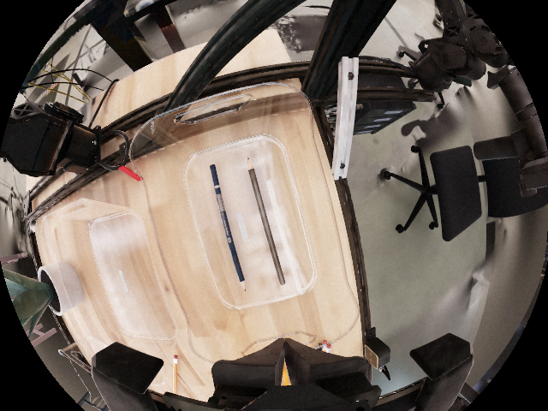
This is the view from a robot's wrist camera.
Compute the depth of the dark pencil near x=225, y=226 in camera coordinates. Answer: 23.5 cm
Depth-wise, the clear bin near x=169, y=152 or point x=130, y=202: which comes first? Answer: the clear bin near x=169, y=152
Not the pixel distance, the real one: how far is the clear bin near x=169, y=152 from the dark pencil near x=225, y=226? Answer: 11.4 cm
